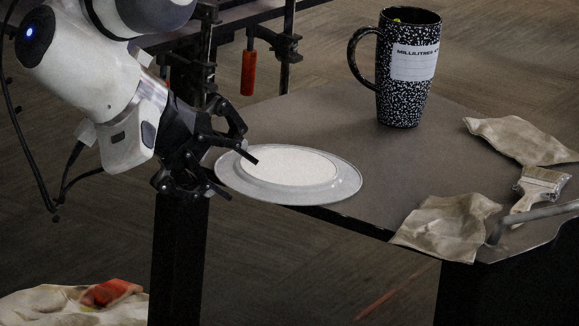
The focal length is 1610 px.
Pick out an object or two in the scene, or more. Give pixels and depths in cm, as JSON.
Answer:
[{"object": "paint brush", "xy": [547, 184], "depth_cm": 207.4}, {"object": "beige cloth", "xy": [443, 219], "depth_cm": 195.9}, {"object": "white plate", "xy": [299, 164], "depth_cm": 205.8}]

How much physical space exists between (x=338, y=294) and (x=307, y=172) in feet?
4.261

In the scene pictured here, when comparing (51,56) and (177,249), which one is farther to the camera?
(177,249)

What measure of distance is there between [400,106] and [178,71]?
420mm

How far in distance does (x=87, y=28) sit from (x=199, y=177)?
0.254 metres

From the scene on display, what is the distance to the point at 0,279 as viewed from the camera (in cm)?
322.4

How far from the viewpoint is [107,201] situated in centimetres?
362.2

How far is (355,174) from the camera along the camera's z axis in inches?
81.46

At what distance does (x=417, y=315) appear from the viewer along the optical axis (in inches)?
128.08

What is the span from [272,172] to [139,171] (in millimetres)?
1805

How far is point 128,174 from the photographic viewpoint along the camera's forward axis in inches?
148.61

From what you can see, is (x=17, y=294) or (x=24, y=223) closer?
(x=17, y=294)

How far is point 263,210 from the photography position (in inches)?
144.10

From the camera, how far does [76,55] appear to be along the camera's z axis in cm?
176.3

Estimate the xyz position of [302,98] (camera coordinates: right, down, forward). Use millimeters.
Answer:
(18, -93, 2324)

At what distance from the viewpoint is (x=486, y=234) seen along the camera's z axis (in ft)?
6.387

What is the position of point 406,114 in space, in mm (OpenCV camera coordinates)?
(163, -68, 2232)

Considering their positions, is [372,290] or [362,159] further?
[372,290]
